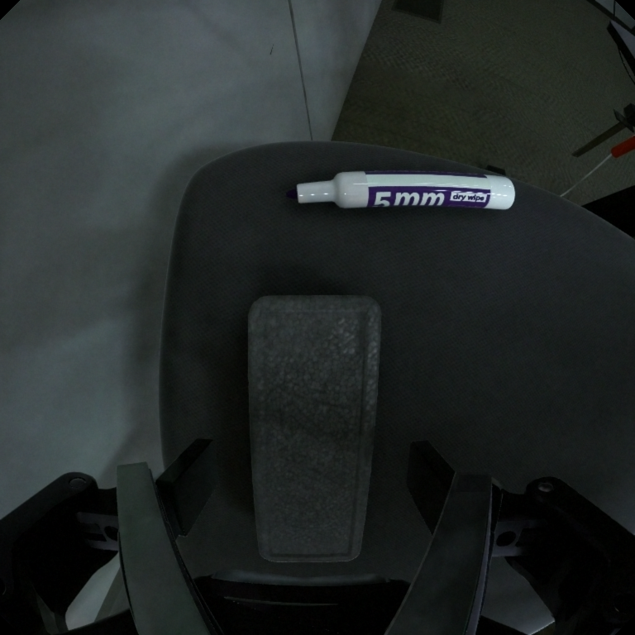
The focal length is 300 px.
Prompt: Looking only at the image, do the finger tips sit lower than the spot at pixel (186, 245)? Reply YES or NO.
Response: YES.

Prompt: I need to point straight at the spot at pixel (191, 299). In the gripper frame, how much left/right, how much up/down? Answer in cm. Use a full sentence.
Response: The alignment correction needed for the spot at pixel (191, 299) in the gripper's frame is 5.8 cm to the left and 6.5 cm up.

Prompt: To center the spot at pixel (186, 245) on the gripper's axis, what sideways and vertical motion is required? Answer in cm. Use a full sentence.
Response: The in-plane displacement from the gripper axis to the spot at pixel (186, 245) amounts to 6.2 cm to the left and 9.2 cm up.

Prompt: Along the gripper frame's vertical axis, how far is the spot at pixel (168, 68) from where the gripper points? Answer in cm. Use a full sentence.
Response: In the gripper frame, the vertical correction needed to align with the spot at pixel (168, 68) is 23.8 cm up.

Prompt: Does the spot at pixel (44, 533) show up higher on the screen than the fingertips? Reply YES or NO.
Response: NO.

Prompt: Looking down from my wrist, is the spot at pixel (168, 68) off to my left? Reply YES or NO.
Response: YES

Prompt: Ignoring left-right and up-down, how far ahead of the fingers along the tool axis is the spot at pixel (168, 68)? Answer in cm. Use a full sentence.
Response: In the pointing direction, the distance still to close between the jaws and the spot at pixel (168, 68) is 3.6 cm.

